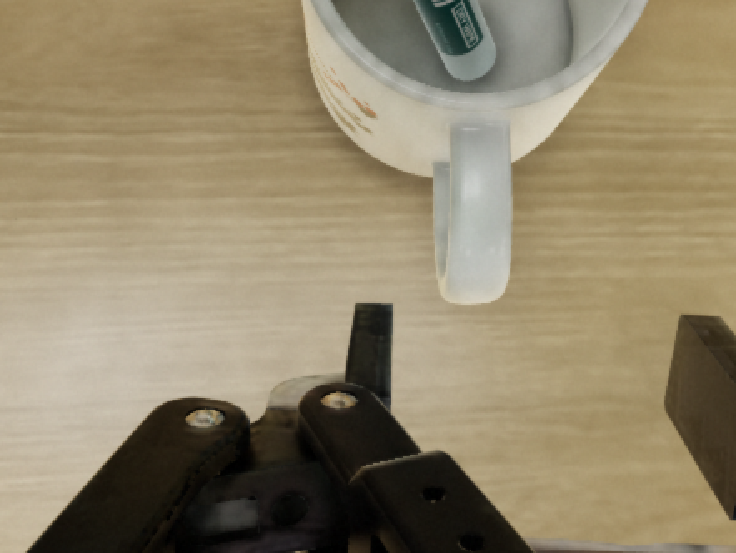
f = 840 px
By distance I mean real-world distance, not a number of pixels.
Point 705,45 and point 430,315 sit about 13.9 centimeters from each other.
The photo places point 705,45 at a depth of 30.5 centimeters.
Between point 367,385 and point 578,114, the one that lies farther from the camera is point 578,114.
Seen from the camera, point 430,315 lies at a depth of 30.6 centimeters.
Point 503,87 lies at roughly 30.0 centimeters from the camera.
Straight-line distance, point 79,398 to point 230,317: 6.3 centimeters.
